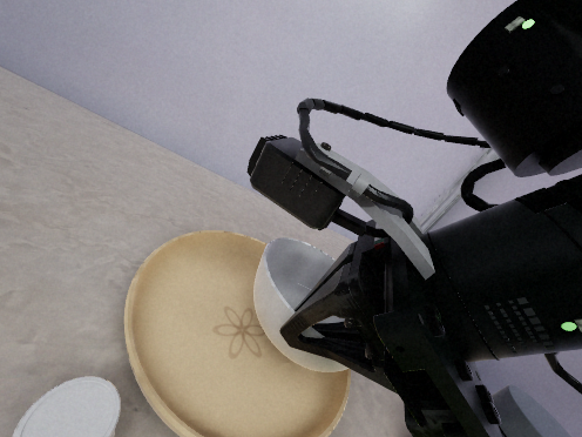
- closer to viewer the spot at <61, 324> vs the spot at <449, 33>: spot at <61, 324>
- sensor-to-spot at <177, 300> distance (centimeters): 20.0
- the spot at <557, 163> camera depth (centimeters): 9.4
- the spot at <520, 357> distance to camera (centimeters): 39.6
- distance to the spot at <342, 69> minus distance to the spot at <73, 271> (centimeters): 27.8
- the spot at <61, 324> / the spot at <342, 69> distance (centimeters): 53.7
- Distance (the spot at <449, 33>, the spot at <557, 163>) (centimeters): 52.8
